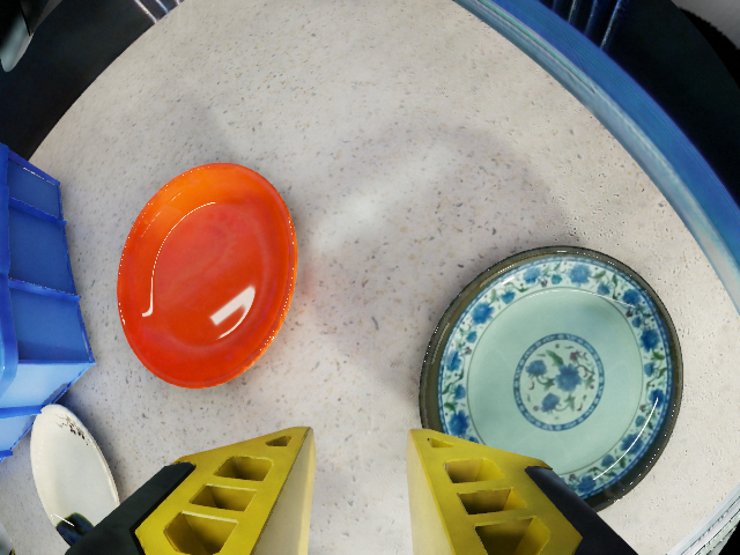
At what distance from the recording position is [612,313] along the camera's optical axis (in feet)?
0.58

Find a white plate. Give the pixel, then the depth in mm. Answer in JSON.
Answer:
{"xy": [65, 490], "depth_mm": 234}

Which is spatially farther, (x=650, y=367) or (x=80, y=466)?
(x=80, y=466)

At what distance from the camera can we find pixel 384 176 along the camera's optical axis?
227 mm

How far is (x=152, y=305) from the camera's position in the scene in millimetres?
240

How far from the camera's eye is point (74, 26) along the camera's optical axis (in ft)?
0.86

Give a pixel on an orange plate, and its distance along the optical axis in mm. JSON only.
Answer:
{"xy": [227, 272], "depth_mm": 232}

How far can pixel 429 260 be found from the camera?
211 millimetres

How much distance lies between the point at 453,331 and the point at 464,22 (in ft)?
0.78

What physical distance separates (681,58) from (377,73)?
0.731 feet

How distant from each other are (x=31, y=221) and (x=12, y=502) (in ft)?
1.24

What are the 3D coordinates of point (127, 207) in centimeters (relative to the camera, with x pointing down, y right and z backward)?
(-6.1, -21.0, -27.2)

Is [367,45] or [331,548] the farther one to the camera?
[367,45]

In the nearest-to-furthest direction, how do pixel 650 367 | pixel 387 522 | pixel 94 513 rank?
pixel 650 367 → pixel 387 522 → pixel 94 513

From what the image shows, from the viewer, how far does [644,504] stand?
155mm

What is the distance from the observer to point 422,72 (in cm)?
23.7

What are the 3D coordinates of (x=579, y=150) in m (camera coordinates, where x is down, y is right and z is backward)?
(-0.081, 0.135, -0.204)

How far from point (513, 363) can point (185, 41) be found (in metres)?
0.42

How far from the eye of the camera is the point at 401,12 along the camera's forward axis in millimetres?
253
